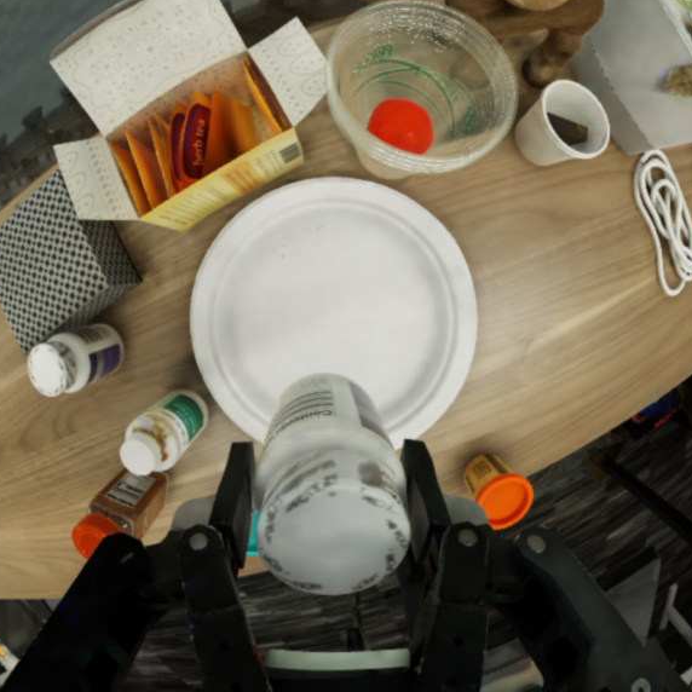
### Is the clear cup at [465, 80] less than 14 cm away from the gripper tips or not?
A: No B: Yes
A

